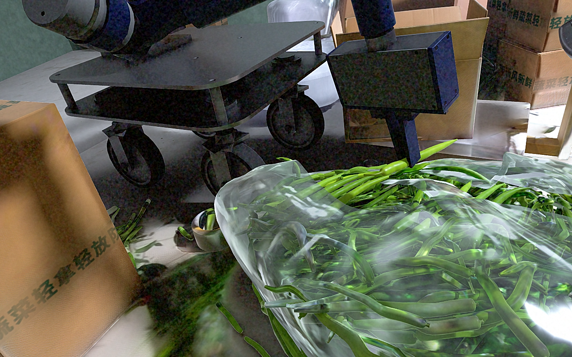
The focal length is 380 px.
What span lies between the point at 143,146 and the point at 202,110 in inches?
11.88

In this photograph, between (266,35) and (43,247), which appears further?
(266,35)

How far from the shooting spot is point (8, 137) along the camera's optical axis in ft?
1.705

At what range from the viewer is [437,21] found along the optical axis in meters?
0.961

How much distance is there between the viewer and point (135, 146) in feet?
3.280

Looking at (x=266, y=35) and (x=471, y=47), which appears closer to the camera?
(x=471, y=47)

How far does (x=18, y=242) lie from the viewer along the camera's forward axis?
548 mm

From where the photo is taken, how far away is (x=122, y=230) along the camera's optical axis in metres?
0.962

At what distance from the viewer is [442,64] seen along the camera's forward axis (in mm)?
424

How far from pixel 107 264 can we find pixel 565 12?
1.328 metres

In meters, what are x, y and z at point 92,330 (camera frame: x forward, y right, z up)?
(0.679, -0.346, -0.272)

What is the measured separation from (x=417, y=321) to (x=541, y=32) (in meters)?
1.183

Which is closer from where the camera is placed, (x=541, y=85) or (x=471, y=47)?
(x=471, y=47)

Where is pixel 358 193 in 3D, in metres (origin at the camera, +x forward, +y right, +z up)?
(0.634, 0.121, -0.025)

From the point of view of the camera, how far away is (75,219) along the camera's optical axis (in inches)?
24.58

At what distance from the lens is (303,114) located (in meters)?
1.077

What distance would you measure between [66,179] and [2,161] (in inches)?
3.78
